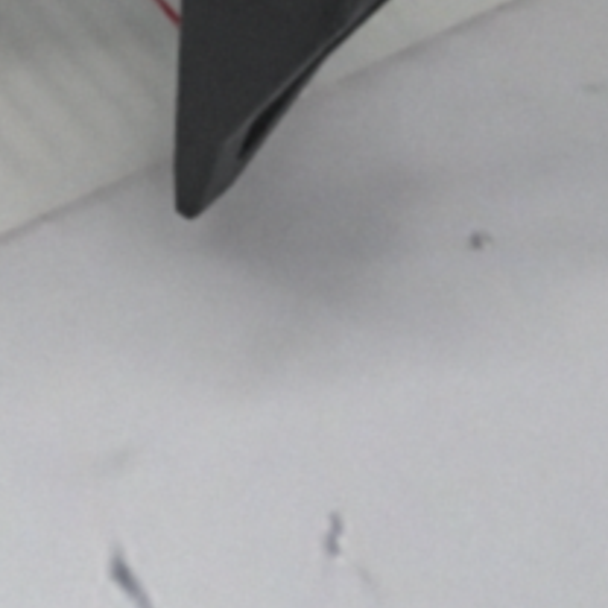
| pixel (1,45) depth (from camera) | 21.1 cm |
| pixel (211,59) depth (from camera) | 13.8 cm |
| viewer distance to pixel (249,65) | 13.3 cm |
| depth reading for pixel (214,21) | 13.0 cm |
